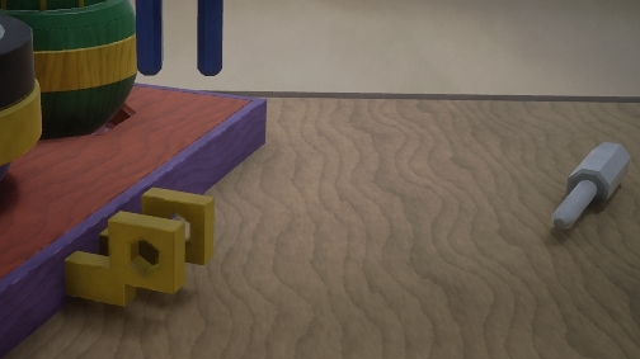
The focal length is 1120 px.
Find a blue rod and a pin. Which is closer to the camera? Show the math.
Blue rod: at (144, 47), depth: about 14.9 cm
Pin: at (597, 180), depth: about 33.1 cm
Comparison: 14.9 < 33.1
Closer: blue rod
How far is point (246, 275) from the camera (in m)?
0.291
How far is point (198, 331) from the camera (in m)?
0.263
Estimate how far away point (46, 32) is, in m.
0.328
